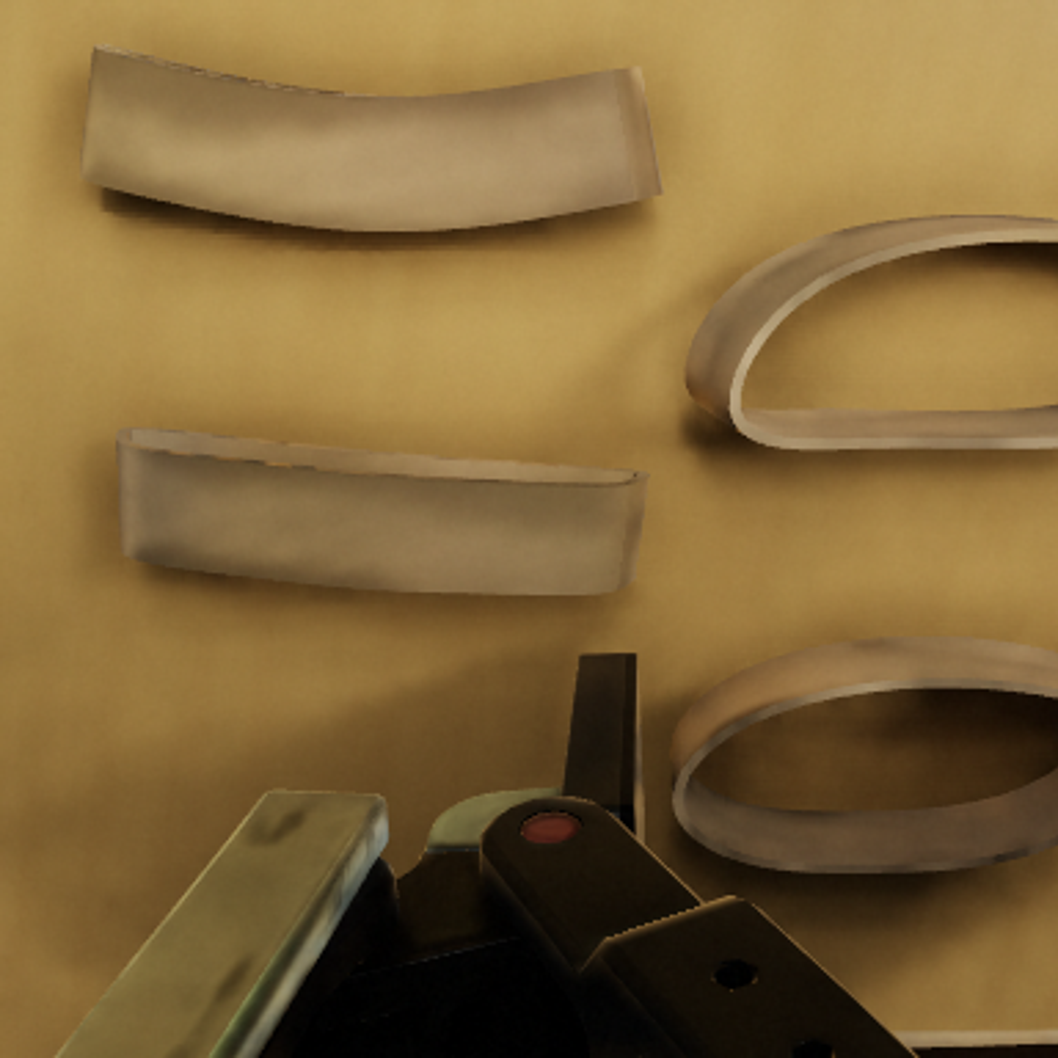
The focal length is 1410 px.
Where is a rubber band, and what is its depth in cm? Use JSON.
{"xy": [1037, 803], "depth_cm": 17.3}
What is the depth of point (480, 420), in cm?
16.1
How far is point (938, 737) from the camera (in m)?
0.175
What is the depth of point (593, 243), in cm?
15.5
